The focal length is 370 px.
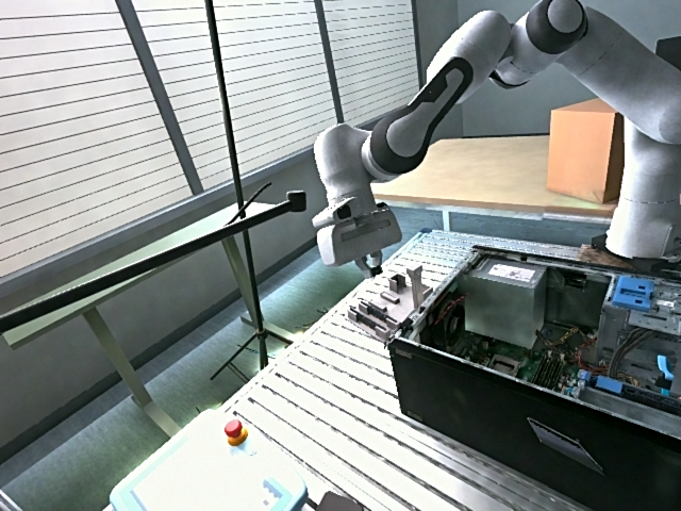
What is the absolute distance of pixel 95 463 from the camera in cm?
179.5

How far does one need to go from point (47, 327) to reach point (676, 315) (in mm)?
1872

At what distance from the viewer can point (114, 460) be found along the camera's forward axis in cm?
178.9

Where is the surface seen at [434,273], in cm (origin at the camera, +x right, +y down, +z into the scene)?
(27.5, 5.1, 108.6)

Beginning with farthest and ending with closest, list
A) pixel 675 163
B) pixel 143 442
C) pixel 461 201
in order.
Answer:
1. pixel 143 442
2. pixel 461 201
3. pixel 675 163

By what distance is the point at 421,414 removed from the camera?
2.127 ft

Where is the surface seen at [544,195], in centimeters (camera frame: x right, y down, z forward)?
(86.7, -25.6, 158.2)

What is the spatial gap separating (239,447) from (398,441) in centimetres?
27.7

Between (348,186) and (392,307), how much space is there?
408 millimetres

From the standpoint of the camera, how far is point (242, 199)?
1241 mm

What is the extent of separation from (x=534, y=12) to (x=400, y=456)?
82.5 cm

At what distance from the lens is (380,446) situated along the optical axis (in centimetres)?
64.3

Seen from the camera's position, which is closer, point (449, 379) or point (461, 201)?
point (449, 379)

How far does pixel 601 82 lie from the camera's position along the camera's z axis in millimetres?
773

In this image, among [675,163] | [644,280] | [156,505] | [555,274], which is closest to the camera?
[156,505]

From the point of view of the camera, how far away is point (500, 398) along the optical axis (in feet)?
1.664

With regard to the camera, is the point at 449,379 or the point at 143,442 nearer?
the point at 449,379

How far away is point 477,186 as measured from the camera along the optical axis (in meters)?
1.820

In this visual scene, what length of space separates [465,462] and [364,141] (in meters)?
0.583

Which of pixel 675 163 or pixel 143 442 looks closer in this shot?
pixel 675 163

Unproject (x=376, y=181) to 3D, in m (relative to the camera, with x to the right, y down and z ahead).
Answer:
(0.072, -0.148, 0.745)

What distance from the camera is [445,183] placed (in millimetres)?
1949

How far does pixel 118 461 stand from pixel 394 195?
1879 millimetres
